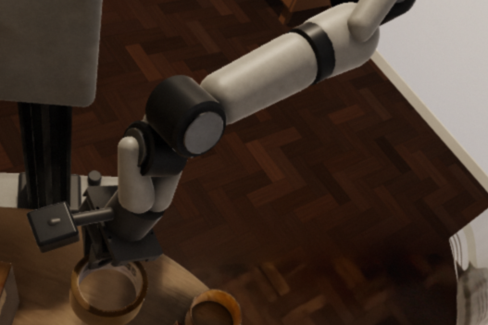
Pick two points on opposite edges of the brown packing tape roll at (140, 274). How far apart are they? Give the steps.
Physical span ≈ 8.9 cm
Opposite edges: (70, 287), (144, 298)
Apparent span = √((144 − 70)² + (298 − 287)²) = 75 px
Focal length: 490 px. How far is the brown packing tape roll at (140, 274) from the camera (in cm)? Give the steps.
Distance = focal length × physical span / apparent span = 490 × 8.9 / 75 = 58.1 cm
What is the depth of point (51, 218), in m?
0.502
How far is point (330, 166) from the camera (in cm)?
210.4
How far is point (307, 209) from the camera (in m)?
1.945
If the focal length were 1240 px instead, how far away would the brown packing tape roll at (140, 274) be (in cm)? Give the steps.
Distance = focal length × physical span / apparent span = 1240 × 8.9 / 75 = 147.1 cm
